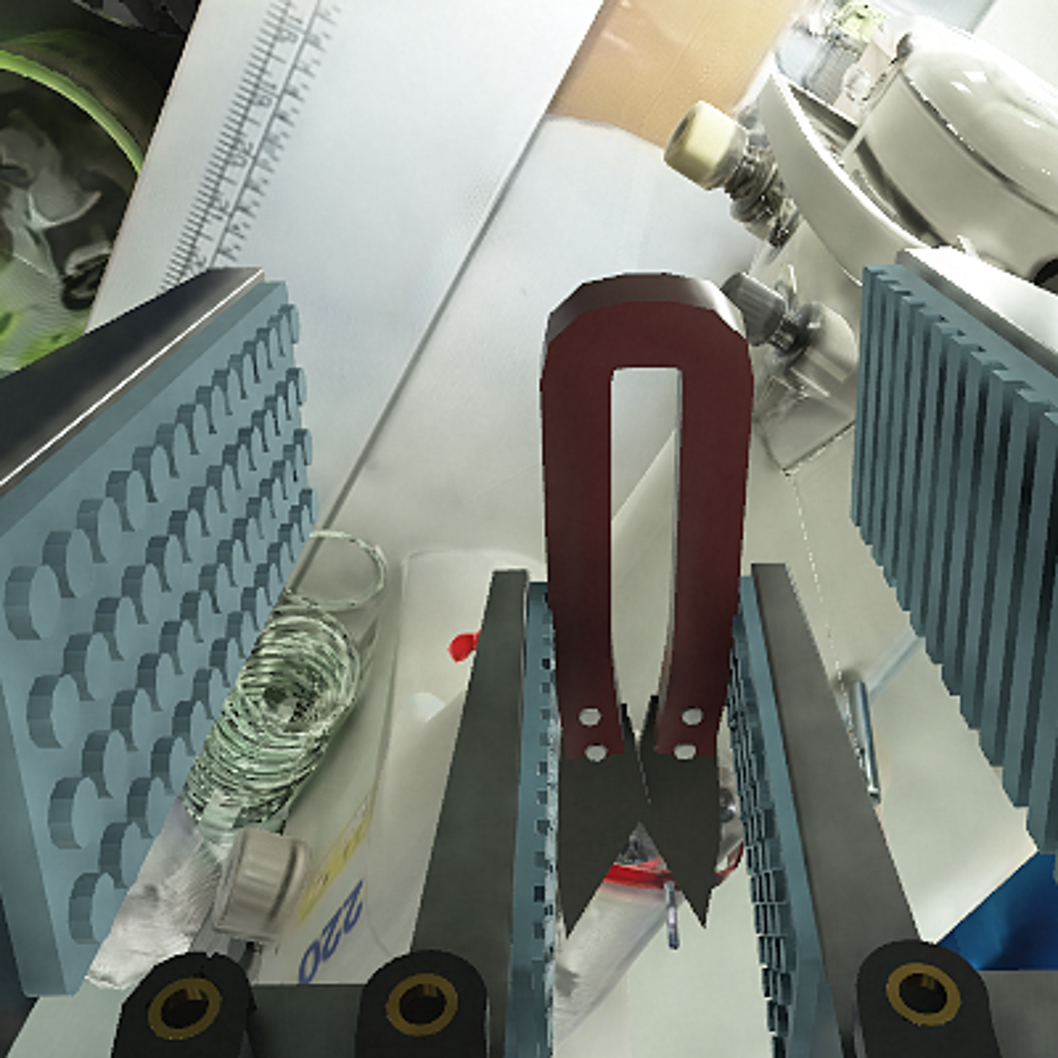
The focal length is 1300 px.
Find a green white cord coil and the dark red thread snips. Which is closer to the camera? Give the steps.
Green white cord coil: pixel (310, 747), depth ≈ 55.5 cm
Dark red thread snips: pixel (651, 781), depth ≈ 18.8 cm
Comparison: 18.8 < 55.5
Answer: dark red thread snips
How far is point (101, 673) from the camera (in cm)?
6.1
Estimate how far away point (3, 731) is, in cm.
5.4
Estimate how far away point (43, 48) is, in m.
1.09
